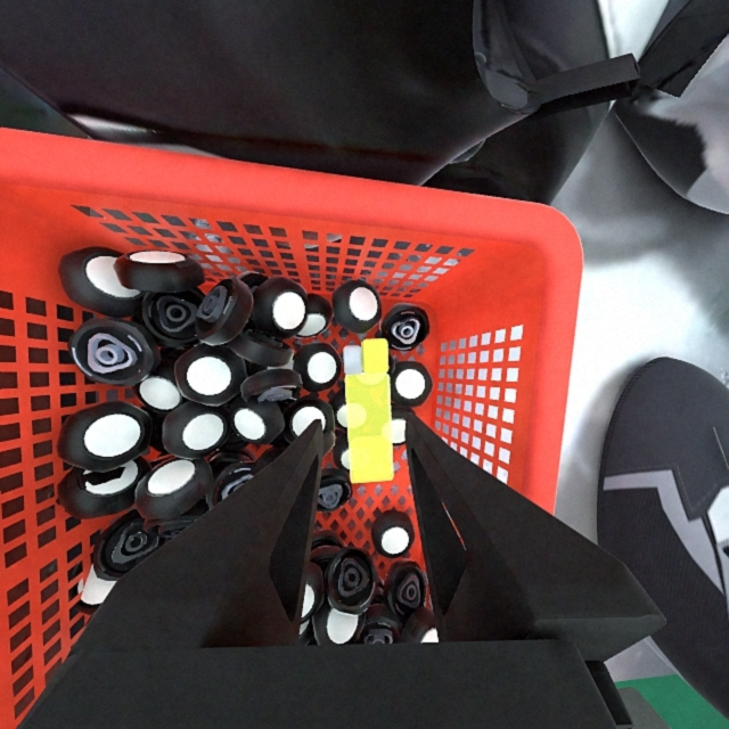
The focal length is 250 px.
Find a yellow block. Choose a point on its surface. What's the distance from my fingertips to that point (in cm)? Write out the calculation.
Where the fingertips would meet: pixel (363, 428), depth: about 11.4 cm
Yellow block: pixel (367, 393), depth: about 13.7 cm
Forward = object depth - fingertip depth = 13.7 - 11.4 = 2.3 cm
Right of the fingertips: about 0.2 cm
Down from the fingertips: about -1.2 cm
Total distance = sqrt(forward^2 + right^2 + down^2) = sqrt(2.3^2 + 0.2^2 + (-1.2)^2) = 2.6 cm
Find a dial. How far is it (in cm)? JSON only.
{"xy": [183, 429], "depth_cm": 11.9}
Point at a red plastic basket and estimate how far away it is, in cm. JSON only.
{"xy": [524, 237], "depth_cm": 9.5}
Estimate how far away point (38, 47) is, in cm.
6.2
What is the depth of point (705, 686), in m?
0.161
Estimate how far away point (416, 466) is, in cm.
9.8
